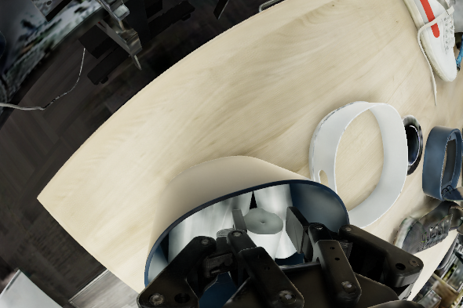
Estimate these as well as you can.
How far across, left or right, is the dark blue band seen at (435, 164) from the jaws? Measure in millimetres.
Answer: right by 331 mm
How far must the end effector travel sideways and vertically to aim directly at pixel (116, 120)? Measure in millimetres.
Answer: left by 119 mm, up by 77 mm
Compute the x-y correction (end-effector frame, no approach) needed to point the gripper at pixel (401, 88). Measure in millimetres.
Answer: right by 230 mm, up by 142 mm
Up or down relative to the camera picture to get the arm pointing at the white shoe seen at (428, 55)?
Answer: up
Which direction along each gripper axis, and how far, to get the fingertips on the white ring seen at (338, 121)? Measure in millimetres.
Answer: right by 77 mm, up by 78 mm, forward by 30 mm
